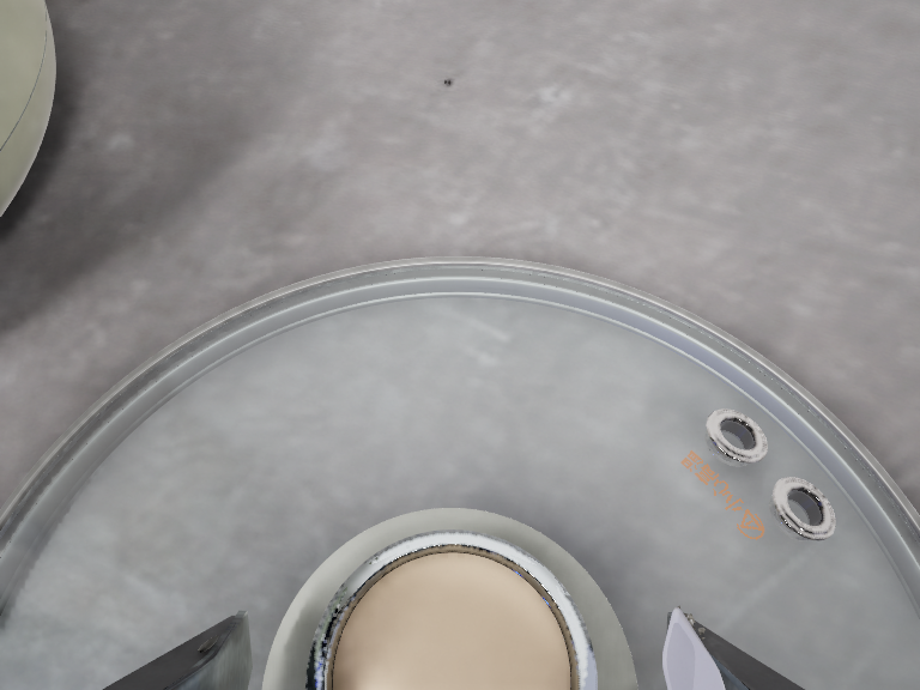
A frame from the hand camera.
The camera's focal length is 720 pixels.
| the surface at column 888, row 232 depth along approach from the jaw tips | 122 mm |
| forward distance from fingertips along the approach axis to the surface at column 758, row 65 | 176 mm |
| left-right and up-down from the tool axis to the surface at column 54, row 337 | Left 120 mm / up 38 mm |
| the surface at column 888, row 232 horizontal offset from tool tip | Right 139 mm |
| the surface at column 758, row 65 left/right of gripper | Right |
| fingertip plane to the surface at column 54, row 337 | 94 mm |
